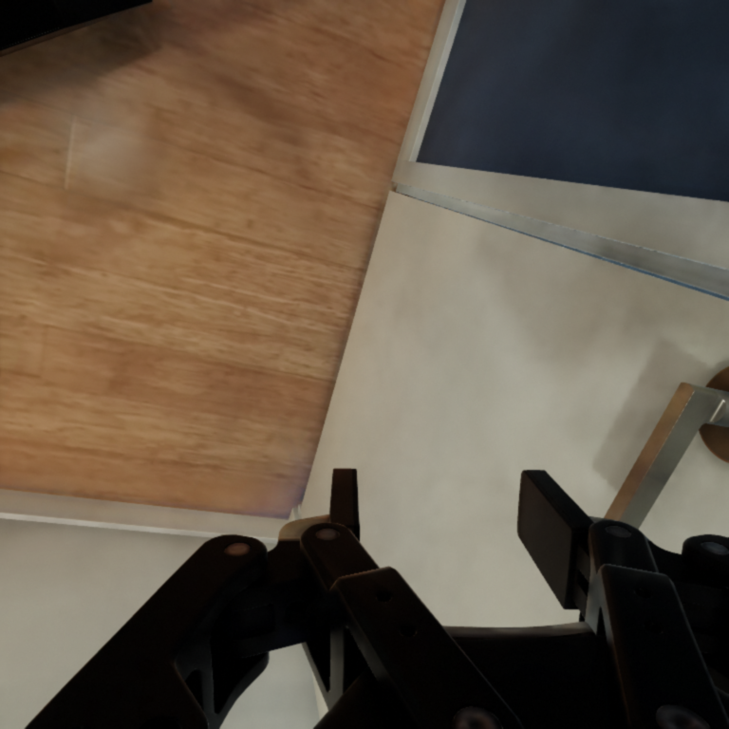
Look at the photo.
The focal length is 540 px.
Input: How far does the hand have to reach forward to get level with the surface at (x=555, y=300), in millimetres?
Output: 393
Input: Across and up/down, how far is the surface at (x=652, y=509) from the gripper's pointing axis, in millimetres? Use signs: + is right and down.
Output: +199, +111
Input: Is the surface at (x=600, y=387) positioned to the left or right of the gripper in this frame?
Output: right
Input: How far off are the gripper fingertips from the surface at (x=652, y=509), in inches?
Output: 12.3
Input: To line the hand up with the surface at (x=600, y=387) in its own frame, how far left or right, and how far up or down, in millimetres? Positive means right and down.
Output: +194, +40
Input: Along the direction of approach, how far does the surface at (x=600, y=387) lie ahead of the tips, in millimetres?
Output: 298
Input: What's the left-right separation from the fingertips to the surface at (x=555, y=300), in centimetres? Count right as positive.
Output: +18.6
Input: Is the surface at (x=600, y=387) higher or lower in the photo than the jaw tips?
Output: higher
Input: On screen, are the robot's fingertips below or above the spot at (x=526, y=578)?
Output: above
